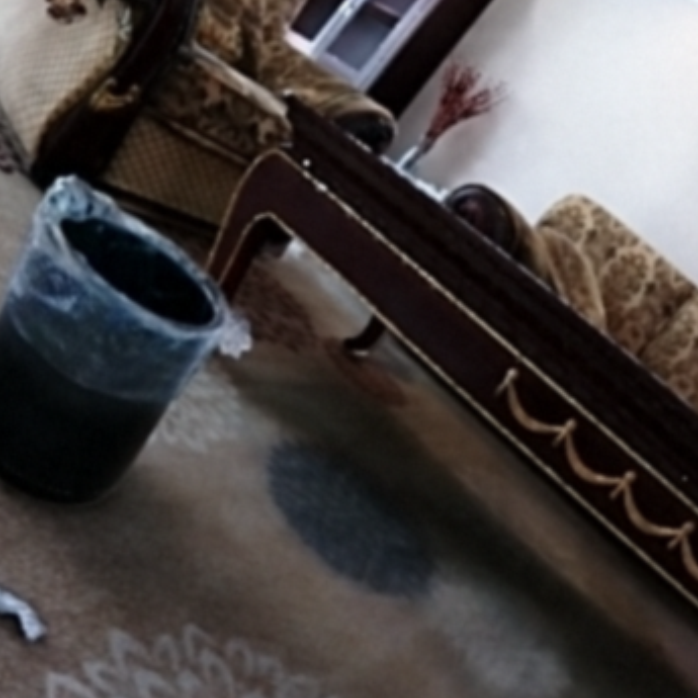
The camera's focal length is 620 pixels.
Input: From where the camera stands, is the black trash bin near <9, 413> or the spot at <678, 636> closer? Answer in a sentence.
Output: I'd say the black trash bin near <9, 413>.
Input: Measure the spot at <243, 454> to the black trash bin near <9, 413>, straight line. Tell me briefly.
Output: Best guess: 18.9 inches.
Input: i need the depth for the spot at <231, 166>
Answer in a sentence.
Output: It's 65.6 inches away.
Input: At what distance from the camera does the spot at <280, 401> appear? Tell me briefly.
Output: About 49.9 inches.
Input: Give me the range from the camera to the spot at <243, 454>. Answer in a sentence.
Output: The camera is 39.8 inches from the spot at <243, 454>.
